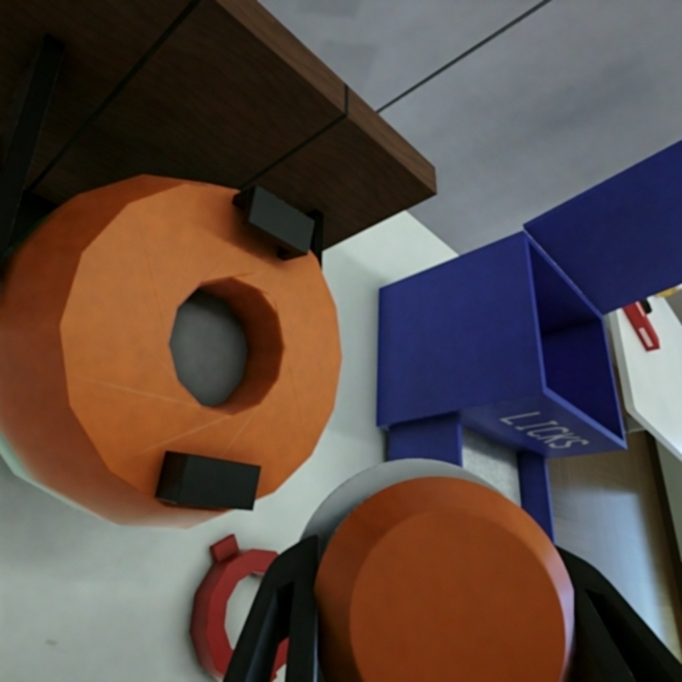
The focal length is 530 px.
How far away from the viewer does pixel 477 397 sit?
358mm

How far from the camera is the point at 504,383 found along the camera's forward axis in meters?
0.35

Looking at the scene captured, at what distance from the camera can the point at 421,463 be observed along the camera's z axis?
0.10m

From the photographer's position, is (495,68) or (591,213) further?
(495,68)

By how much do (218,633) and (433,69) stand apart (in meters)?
0.39

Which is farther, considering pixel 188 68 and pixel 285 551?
pixel 188 68

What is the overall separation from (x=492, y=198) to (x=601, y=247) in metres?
0.15

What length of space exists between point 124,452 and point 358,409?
275 millimetres

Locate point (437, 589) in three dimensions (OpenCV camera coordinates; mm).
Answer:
(12, 32, 68)

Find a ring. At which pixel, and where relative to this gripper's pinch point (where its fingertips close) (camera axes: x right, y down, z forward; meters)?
[218, 577], offset (-0.075, 0.080, 0.178)

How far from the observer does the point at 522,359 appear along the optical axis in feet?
1.14

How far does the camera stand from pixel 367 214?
10.15 inches

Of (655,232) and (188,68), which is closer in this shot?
(188,68)

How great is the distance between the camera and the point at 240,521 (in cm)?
29.7

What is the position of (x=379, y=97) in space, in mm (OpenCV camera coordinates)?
(31, -193, 422)

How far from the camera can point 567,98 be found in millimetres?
419

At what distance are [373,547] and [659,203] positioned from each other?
1.264 ft

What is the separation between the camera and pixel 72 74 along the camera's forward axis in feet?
0.61
